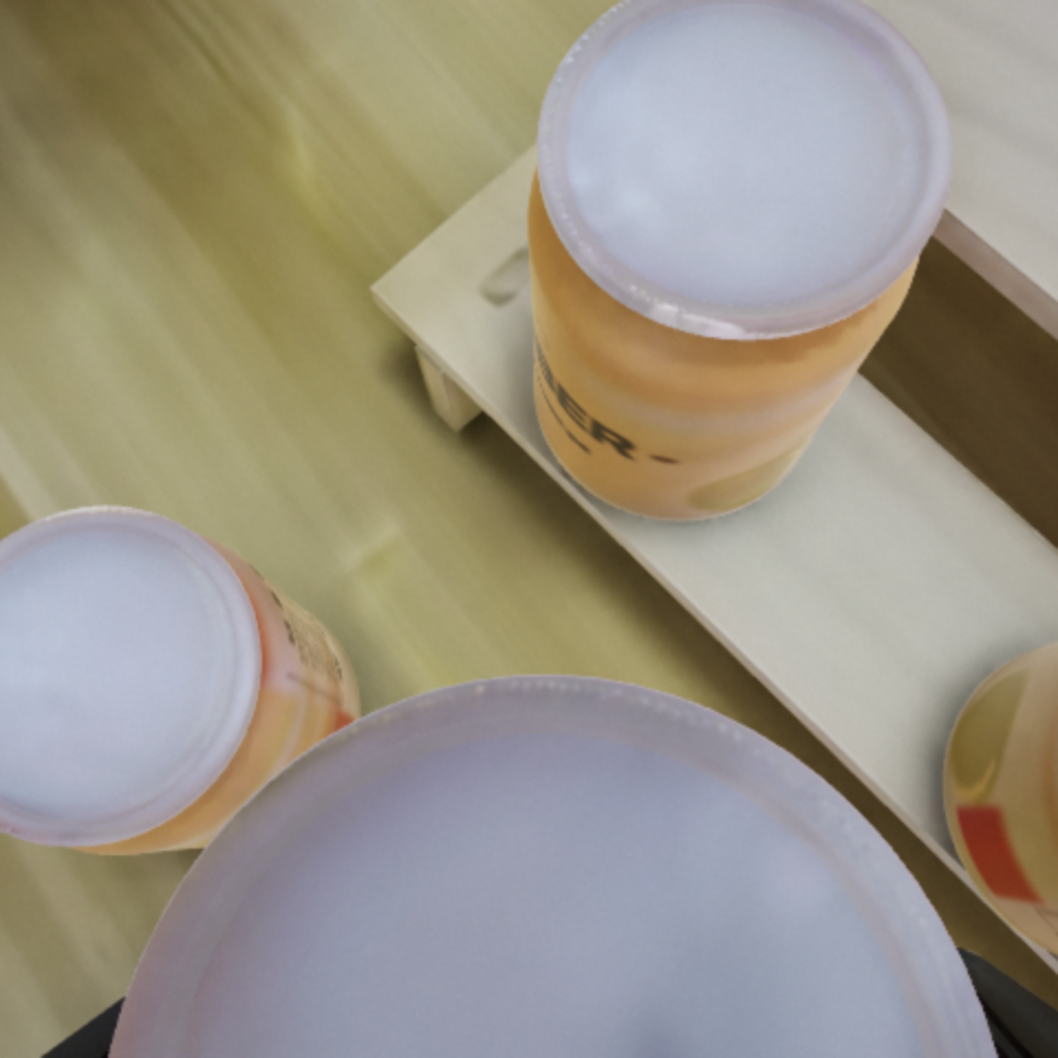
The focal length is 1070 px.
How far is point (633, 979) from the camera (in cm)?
7.3
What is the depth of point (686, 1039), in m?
0.072
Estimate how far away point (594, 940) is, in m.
0.074
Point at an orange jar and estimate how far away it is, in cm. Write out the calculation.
Pixel: (741, 206)
Edge pixels: (529, 260), (918, 260)
Size in the image = 918 - 529 = 389 px
Actual size ≈ 5.8 cm
Distance = focal length · actual size / size in the image = 1070 · 5.8 / 389 = 16.0 cm
